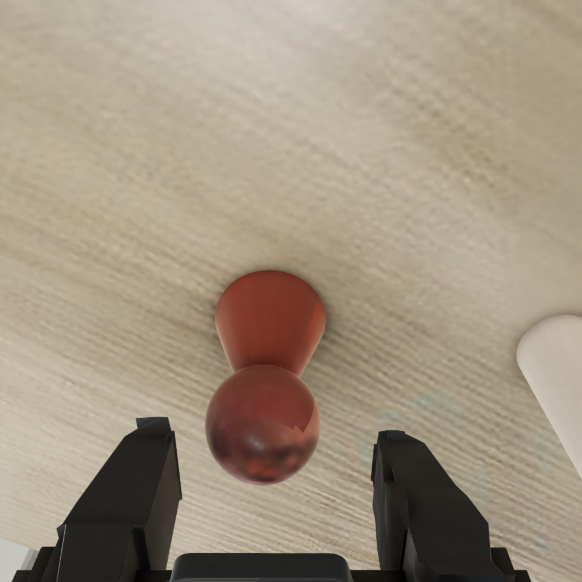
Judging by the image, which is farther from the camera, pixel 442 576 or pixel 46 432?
pixel 46 432

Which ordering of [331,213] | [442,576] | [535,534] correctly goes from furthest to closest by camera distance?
[535,534], [331,213], [442,576]

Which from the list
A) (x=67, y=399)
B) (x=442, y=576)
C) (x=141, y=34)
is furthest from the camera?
(x=67, y=399)

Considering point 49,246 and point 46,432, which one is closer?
point 49,246

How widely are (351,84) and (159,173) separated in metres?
0.065

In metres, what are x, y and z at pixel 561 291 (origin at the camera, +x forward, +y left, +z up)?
(0.209, -0.094, 0.000)

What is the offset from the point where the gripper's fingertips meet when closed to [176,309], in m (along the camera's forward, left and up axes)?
(0.059, 0.037, 0.035)

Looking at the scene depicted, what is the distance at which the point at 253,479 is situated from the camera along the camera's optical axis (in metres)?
0.154

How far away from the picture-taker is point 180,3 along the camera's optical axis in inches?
6.57

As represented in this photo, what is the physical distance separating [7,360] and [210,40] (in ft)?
0.451

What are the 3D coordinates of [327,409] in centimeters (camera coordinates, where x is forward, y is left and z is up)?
(23.4, -1.4, -4.6)

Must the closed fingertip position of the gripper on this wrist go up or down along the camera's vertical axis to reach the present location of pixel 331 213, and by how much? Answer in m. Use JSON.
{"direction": "up", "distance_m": 0.067}

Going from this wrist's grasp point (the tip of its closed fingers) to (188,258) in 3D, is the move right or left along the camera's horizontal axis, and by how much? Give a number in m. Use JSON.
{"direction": "left", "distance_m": 0.031}

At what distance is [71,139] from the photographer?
0.607ft

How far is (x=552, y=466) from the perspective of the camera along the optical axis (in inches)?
9.76

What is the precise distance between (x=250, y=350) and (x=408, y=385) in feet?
0.250

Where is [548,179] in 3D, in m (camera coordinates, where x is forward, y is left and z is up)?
(0.190, -0.081, 0.035)

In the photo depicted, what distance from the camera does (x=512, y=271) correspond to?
0.206 meters

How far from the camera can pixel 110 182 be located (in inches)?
7.54

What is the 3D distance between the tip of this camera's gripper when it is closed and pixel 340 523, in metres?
0.129

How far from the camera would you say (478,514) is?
11.7 centimetres

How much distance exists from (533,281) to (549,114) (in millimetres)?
57

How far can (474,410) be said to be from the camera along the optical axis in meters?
0.234

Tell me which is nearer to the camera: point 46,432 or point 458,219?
point 458,219

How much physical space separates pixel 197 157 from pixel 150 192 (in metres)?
0.020

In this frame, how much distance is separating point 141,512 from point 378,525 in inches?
2.16

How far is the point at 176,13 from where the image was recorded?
0.168 metres
